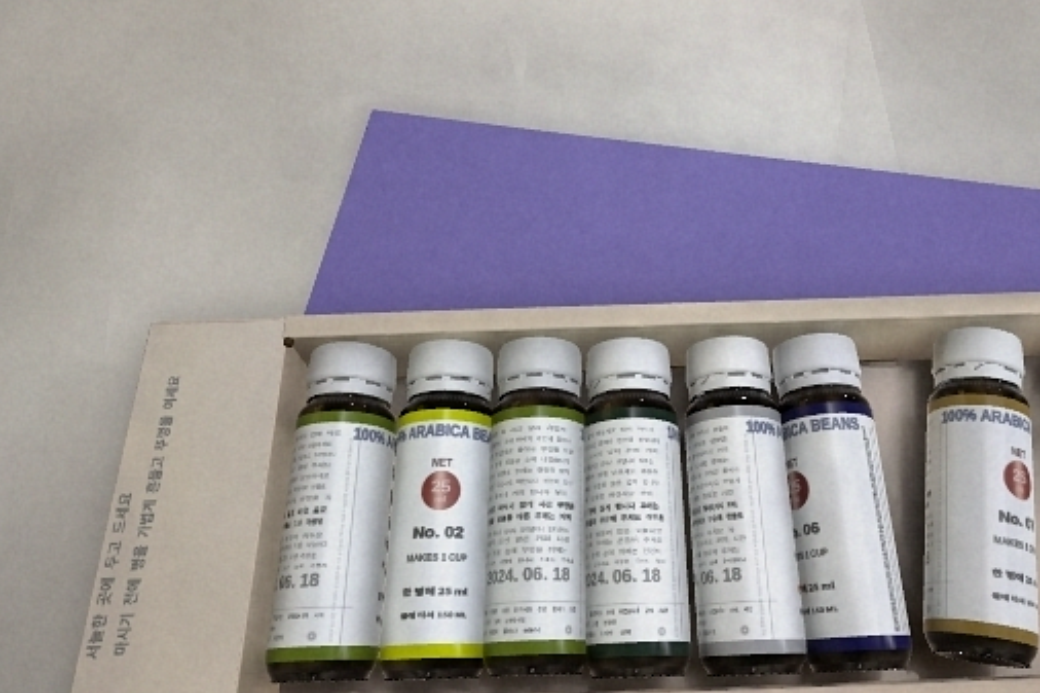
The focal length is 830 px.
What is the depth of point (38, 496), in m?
0.217
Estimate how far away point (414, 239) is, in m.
0.247
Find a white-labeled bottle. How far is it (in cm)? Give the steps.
Location: (338, 529)
Edges: (319, 682), (343, 393)
Span in the image = √((343 − 319)² + (682 − 393)²) = 290 px
Actual span ≈ 6.4 cm
Depth = focal length × actual span / span in the image = 830 × 6.4 / 290 = 18.3 cm
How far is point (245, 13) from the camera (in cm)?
28.5
